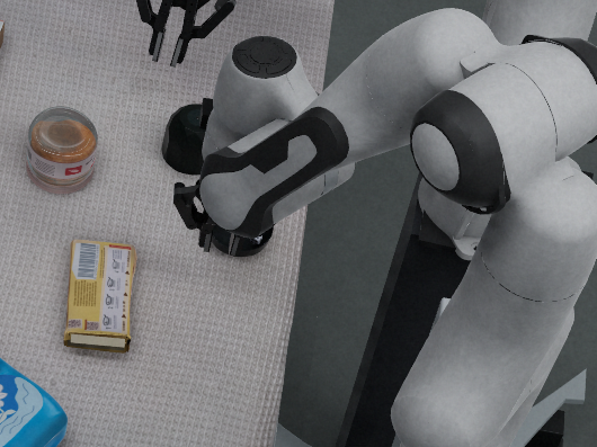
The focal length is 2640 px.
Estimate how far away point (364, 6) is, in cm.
440.7
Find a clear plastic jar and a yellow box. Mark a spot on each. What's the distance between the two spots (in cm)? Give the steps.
Clear plastic jar: pixel (70, 137), depth: about 316.9 cm
Yellow box: pixel (109, 306), depth: about 308.1 cm
Gap in the image plane: about 20.8 cm
Depth gap = 316.9 - 308.1 = 8.8 cm
Straight-line distance = sqrt(gap in the image plane^2 + depth gap^2) = sqrt(20.8^2 + 8.8^2) = 22.6 cm
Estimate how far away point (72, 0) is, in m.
3.39
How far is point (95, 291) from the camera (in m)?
3.09
